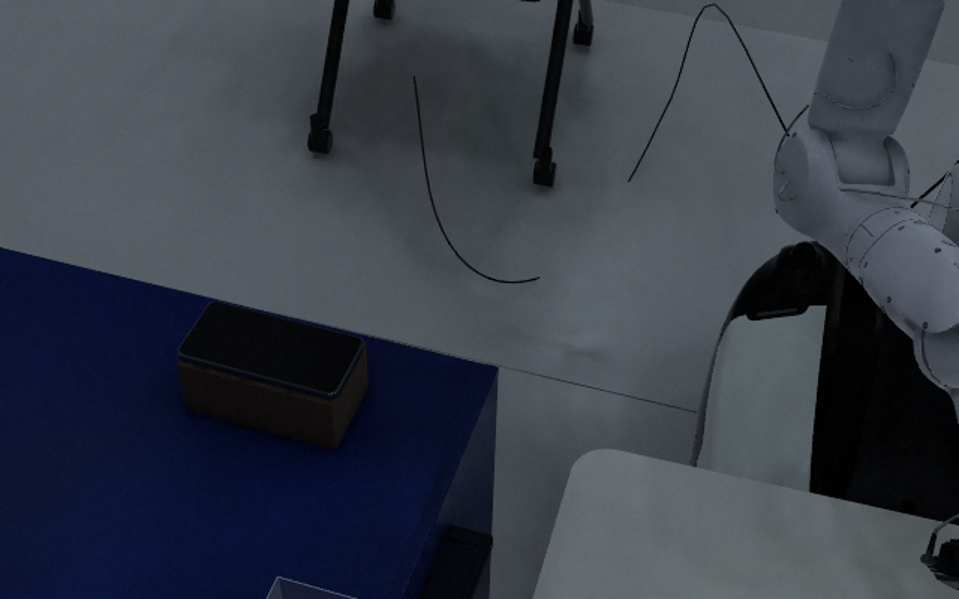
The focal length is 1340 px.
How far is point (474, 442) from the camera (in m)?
1.267
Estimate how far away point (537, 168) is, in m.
2.802
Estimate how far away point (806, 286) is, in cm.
209.6
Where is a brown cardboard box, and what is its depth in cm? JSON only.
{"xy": [291, 421], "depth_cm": 121.7}
